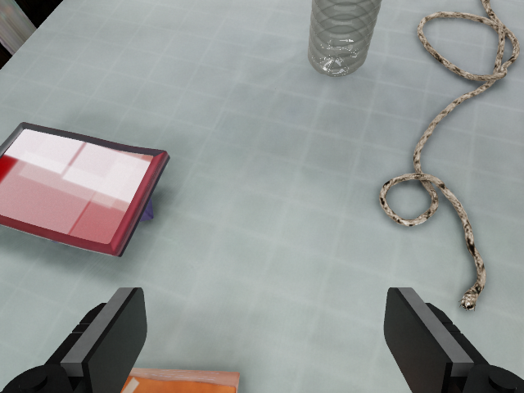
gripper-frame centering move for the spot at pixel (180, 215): 72 mm to the left; 22 mm down.
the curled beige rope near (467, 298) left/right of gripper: Right.
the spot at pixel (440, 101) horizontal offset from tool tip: 171 mm to the right.
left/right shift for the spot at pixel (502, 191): 201 mm to the right.
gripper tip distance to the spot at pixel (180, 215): 182 mm.
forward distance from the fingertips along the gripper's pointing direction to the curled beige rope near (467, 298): 102 mm.
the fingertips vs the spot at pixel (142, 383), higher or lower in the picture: Higher.
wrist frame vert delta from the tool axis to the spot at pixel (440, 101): 73 mm up.
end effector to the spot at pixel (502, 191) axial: 161 mm.
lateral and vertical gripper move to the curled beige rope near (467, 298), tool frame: 146 mm to the right; 64 mm down.
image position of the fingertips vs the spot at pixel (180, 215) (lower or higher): Lower.
